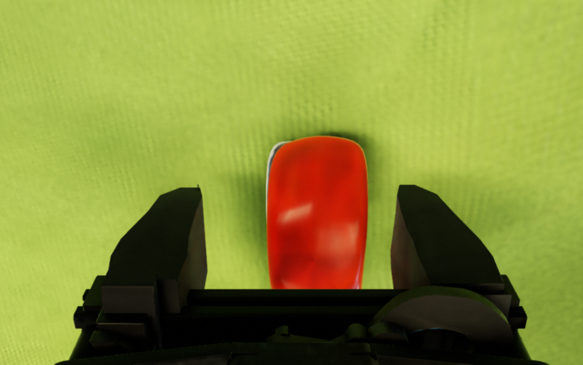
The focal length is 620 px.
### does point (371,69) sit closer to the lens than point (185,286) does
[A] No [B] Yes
A

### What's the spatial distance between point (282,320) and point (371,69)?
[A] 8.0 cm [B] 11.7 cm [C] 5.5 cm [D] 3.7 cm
A

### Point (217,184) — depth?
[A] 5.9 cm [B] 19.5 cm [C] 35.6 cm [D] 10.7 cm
B

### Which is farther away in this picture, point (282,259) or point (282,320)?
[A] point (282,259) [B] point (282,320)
A

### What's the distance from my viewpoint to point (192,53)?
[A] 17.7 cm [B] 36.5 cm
A

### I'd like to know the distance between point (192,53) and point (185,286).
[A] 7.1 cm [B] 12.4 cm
A

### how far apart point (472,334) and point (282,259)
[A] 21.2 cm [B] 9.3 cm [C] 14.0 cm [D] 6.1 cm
D

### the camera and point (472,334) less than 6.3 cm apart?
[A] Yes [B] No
B

